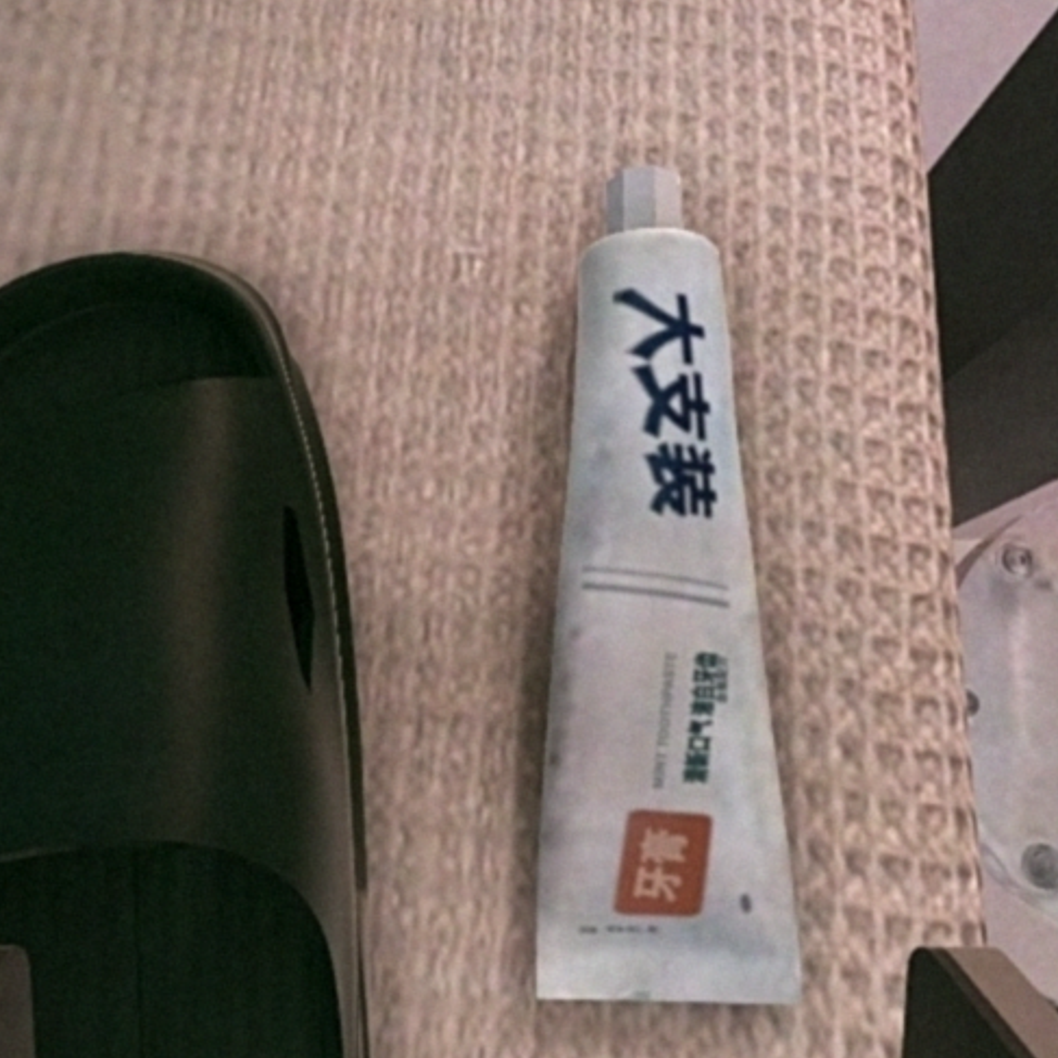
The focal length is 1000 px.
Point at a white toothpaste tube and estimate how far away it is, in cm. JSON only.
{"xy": [618, 815], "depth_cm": 20.4}
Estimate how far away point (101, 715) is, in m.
0.158
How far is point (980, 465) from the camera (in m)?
0.667
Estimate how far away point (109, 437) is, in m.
0.195
